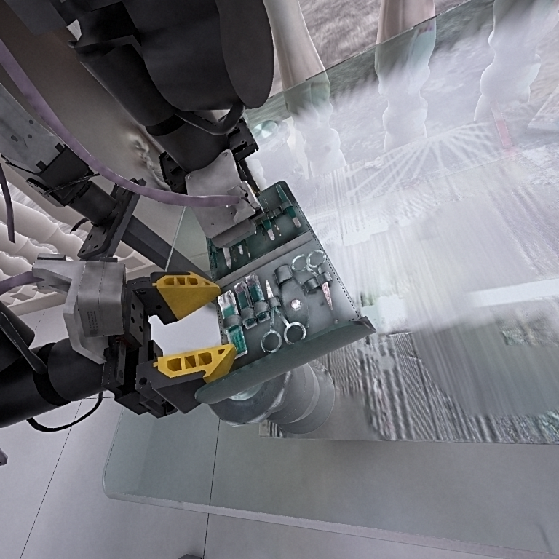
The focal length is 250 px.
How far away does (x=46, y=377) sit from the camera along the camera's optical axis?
208 millimetres

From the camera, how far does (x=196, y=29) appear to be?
12.8 centimetres

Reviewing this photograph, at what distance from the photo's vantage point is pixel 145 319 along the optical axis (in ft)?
0.87

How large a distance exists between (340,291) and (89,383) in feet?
0.74

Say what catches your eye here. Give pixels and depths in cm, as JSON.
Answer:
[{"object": "scissors", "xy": [279, 344], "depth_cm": 22.1}, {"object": "dark green manicure case", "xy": [271, 260], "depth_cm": 28.1}, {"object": "small silver-teal block", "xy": [244, 296], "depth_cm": 25.7}]

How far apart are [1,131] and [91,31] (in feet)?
0.92

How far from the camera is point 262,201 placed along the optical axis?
13.30 inches

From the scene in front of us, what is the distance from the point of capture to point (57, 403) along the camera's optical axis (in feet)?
0.70

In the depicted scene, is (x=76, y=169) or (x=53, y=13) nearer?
(x=53, y=13)

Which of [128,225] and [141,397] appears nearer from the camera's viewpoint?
[141,397]

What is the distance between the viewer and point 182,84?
151 millimetres

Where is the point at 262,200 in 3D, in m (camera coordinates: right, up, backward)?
(-0.023, 0.107, -0.339)

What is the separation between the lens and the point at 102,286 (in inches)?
6.41

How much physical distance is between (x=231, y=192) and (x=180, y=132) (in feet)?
0.22

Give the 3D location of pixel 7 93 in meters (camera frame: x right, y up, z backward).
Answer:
(-0.334, 0.229, -0.309)

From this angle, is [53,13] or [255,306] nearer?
[53,13]

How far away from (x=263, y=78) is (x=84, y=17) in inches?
4.68

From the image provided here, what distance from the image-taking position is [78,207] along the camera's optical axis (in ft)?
1.49
